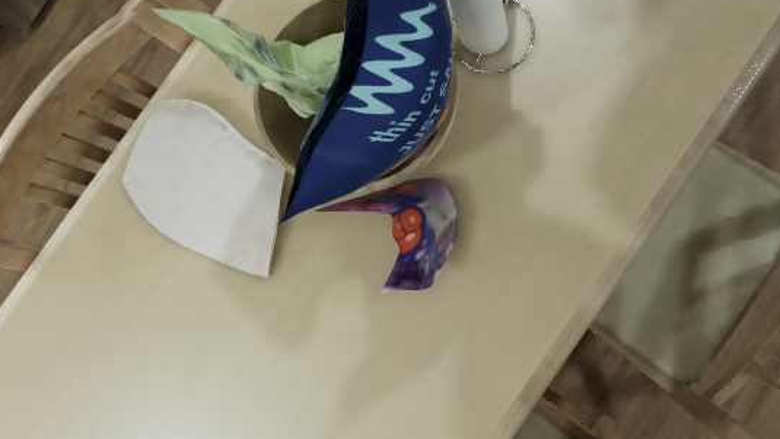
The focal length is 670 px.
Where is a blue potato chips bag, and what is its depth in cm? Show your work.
Position in the image: (385, 86)
Edge pixels: (337, 71), (448, 100)
Size in the image = √((448 - 337)² + (100 - 71)²) = 115 px
Real size ≈ 12.6 cm
Distance from the camera = focal length × real size / size in the image = 670 × 12.6 / 115 = 73.4 cm
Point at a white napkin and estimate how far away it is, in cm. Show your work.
Position in the image: (209, 188)
Edge pixels: (185, 246), (236, 131)
Size in the image = √((236 - 185)² + (246 - 131)²) = 126 px
Real size ≈ 19.3 cm
Distance from the camera = focal length × real size / size in the image = 670 × 19.3 / 126 = 102.6 cm
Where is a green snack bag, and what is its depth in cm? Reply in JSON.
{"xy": [286, 63], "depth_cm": 90.1}
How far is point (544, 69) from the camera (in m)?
0.985
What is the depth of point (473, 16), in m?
0.847
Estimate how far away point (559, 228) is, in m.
0.949
